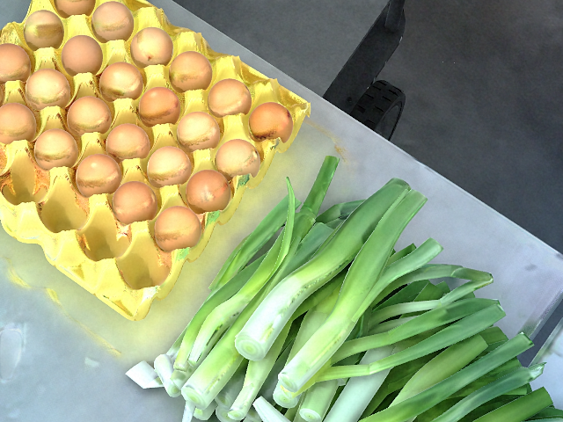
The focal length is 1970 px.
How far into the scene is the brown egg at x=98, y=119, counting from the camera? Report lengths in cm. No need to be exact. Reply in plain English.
Measured from the camera, the brown egg at x=98, y=119 is 192 centimeters away.
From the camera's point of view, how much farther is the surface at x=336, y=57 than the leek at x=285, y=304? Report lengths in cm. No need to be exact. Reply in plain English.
Seen from the camera, the surface at x=336, y=57 lies further off than the leek at x=285, y=304 by about 77 centimeters.
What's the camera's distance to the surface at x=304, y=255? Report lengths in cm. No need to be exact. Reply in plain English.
From the viewpoint of this photo, the surface at x=304, y=255 is 186 centimeters away.
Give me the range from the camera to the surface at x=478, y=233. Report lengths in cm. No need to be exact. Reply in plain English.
The z-distance from the camera to the surface at x=478, y=233 is 197 centimeters.
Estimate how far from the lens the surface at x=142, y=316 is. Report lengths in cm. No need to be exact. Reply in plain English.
Relative to the camera, the surface at x=142, y=316 sits at a depth of 185 centimeters.
